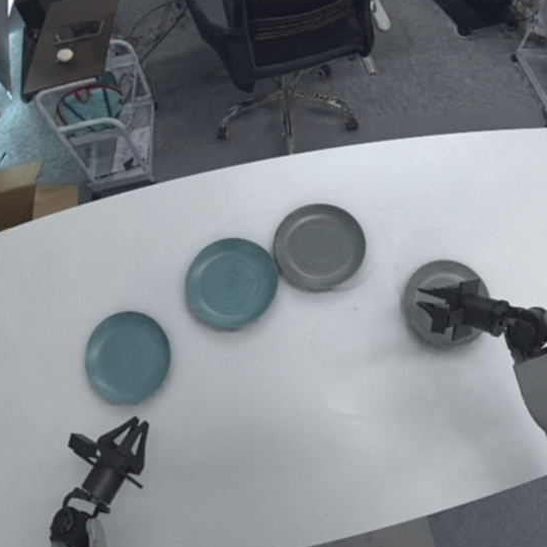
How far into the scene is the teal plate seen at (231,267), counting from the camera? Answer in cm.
around 97.1 centimetres
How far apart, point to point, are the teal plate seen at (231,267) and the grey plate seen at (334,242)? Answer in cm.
around 21.3 centimetres
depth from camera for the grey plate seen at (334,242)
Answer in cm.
around 97.7 centimetres
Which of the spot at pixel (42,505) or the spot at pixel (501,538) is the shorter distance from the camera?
the spot at pixel (42,505)
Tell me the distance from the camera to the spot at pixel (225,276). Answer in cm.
around 96.6 centimetres
